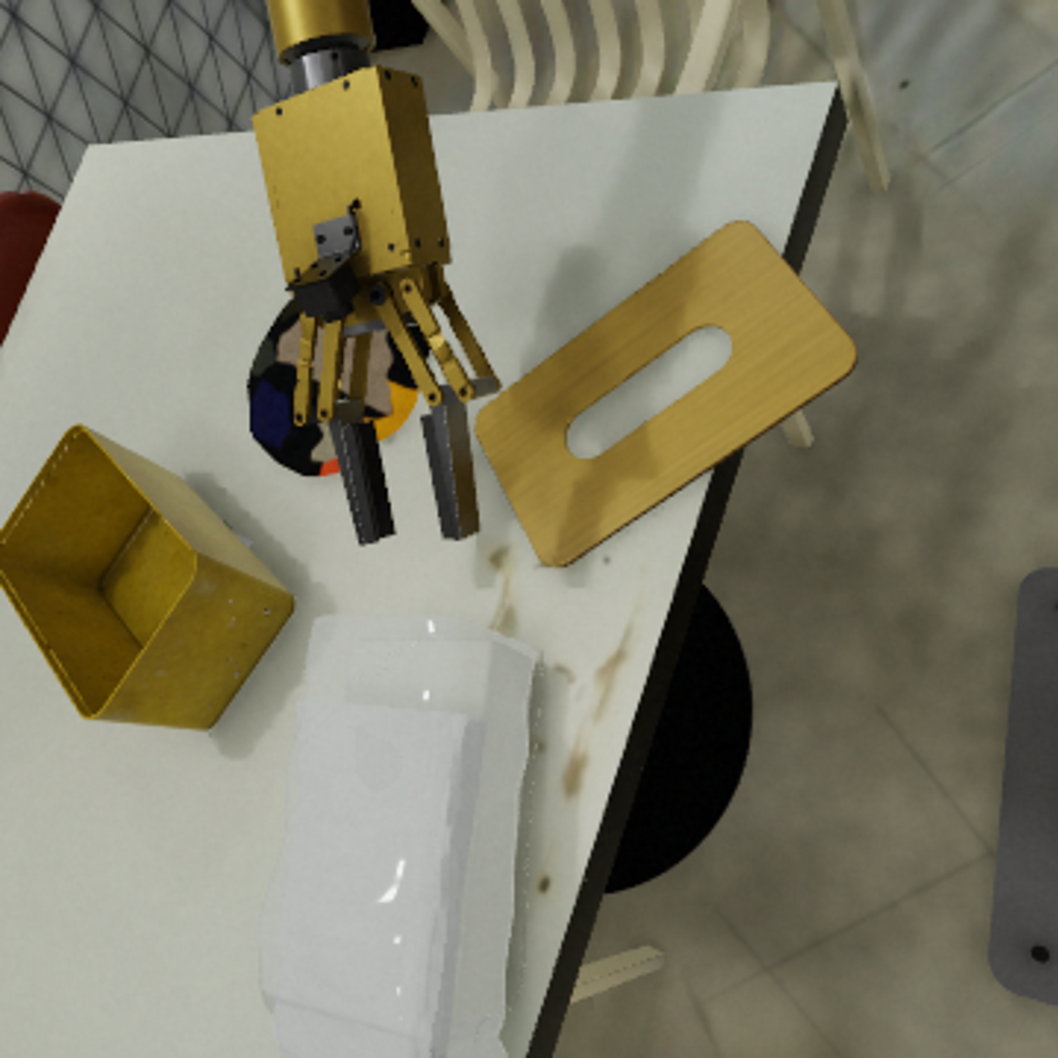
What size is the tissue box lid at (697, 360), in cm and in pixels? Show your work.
Actual span ~ 20.7 cm
Opposite edges: (505, 493), (807, 286)
Apparent span = sqrt((807 - 505)**2 + (493 - 286)**2) = 366 px
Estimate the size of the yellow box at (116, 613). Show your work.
Actual span ~ 16.9 cm
Opposite edges: (64, 687), (198, 497)
Apparent span = sqrt((198 - 64)**2 + (687 - 497)**2) = 232 px
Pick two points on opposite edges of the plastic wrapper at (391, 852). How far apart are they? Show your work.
Actual span ~ 19.5 cm
Opposite edges: (379, 1030), (409, 614)
Apparent span = sqrt((409 - 379)**2 + (1030 - 614)**2) = 417 px
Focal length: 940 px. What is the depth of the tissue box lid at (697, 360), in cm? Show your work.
Depth = focal length * actual span / apparent span = 940 * 20.7 / 366 = 53.2 cm
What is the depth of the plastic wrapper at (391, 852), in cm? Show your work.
Depth = focal length * actual span / apparent span = 940 * 19.5 / 417 = 44.0 cm
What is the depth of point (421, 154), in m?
0.470
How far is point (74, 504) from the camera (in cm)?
72.4
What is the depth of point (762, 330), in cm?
52.2
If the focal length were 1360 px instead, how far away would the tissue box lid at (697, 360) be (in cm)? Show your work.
Depth = focal length * actual span / apparent span = 1360 * 20.7 / 366 = 76.9 cm
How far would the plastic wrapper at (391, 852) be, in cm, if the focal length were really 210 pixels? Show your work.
Depth = focal length * actual span / apparent span = 210 * 19.5 / 417 = 9.8 cm
